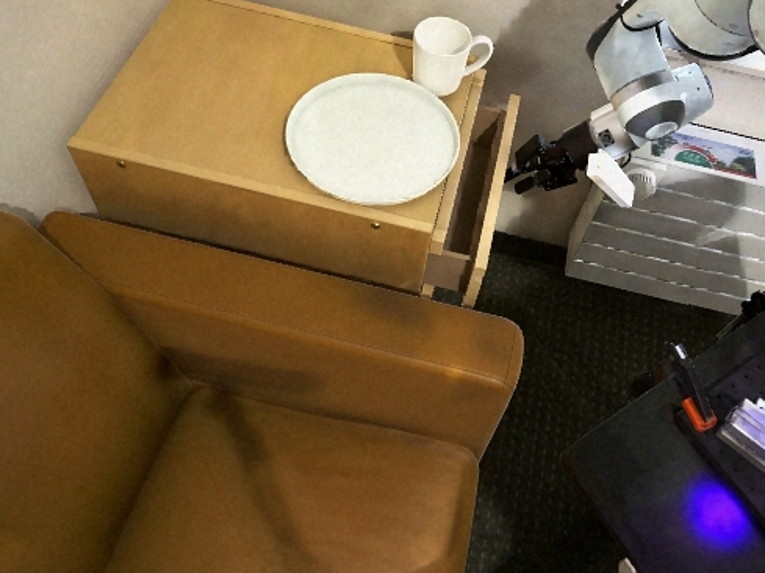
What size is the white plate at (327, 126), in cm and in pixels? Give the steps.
True span ≈ 26.4 cm
Edges: (286, 139), (459, 139)
Apparent span = 459 - 286 = 173 px
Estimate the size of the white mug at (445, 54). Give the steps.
True span ≈ 11.7 cm
Edges: (426, 89), (462, 24)
Apparent span = √((462 - 426)² + (89 - 24)²) = 74 px
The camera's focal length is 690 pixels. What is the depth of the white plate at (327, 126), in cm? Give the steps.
Distance from the camera = focal length × true span / apparent span = 690 × 26.4 / 173 = 105.3 cm
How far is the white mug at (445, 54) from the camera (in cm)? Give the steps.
Distance from the camera = focal length × true span / apparent span = 690 × 11.7 / 74 = 109.1 cm
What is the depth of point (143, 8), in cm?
119.2
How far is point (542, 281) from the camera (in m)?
1.808
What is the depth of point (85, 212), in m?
1.161
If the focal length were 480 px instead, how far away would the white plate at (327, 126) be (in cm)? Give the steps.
Distance from the camera = focal length × true span / apparent span = 480 × 26.4 / 173 = 73.2 cm
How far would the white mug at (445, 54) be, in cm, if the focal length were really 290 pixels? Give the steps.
Distance from the camera = focal length × true span / apparent span = 290 × 11.7 / 74 = 45.9 cm
